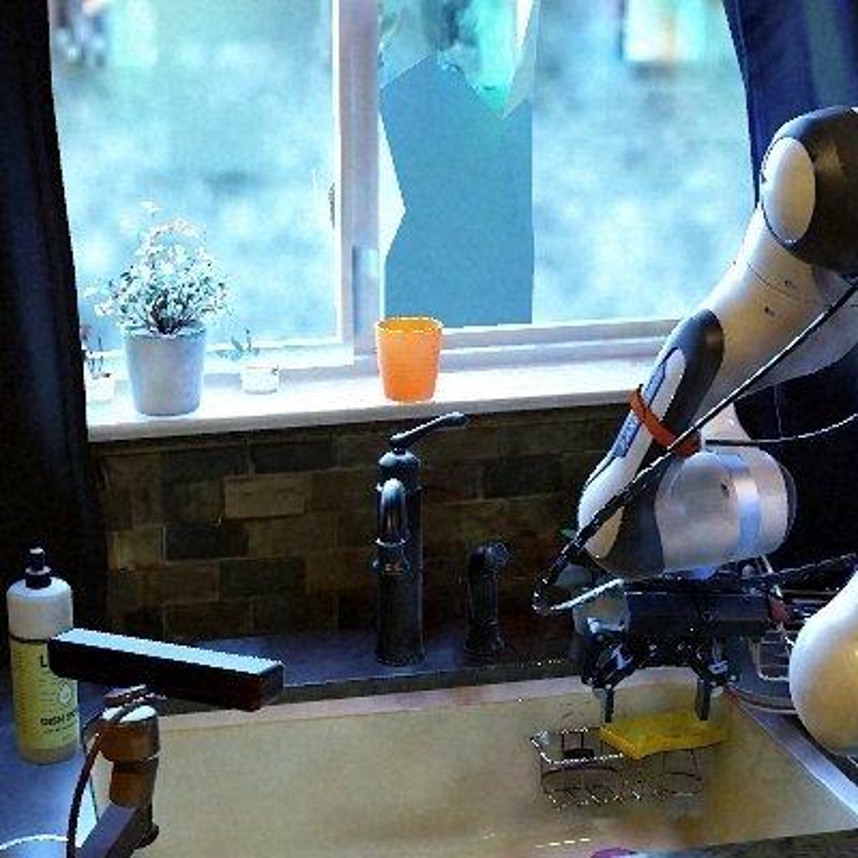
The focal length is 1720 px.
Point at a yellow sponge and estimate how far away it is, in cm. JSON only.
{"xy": [676, 736], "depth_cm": 183.4}
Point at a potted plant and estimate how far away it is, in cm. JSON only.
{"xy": [170, 389], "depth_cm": 186.2}
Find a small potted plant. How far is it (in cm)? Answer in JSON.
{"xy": [95, 389], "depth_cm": 191.0}
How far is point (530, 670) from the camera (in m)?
1.895
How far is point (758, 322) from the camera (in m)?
1.289
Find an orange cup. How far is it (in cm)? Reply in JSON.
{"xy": [412, 352], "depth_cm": 188.3}
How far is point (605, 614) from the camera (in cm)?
192.9
